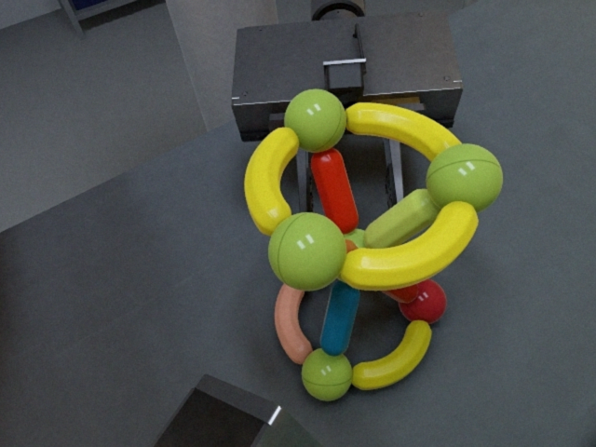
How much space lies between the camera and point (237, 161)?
47.2 cm

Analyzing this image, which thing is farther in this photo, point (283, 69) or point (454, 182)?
point (283, 69)

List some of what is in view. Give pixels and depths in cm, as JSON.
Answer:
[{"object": "yellow curved stick", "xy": [400, 260], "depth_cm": 18.7}, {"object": "green ball", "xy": [467, 178], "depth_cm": 19.9}]

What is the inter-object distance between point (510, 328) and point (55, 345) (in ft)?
1.15

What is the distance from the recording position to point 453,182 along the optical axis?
0.20 m

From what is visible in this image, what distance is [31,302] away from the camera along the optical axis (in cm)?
38.4

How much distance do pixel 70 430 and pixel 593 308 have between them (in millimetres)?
388

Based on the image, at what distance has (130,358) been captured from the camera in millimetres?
342

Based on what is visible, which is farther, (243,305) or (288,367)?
(243,305)

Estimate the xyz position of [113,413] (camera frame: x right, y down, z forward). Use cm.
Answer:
(-13.2, 13.5, 31.7)

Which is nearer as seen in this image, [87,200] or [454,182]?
[454,182]

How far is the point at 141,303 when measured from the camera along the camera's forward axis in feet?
1.22

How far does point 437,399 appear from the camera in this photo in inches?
11.94

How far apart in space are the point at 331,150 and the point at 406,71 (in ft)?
0.38

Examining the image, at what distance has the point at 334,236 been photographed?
7.30 inches

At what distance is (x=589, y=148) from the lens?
43.5 cm

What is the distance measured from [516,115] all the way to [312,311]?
31.1cm

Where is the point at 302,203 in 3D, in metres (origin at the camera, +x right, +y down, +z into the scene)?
(0.003, -0.013, 0.293)
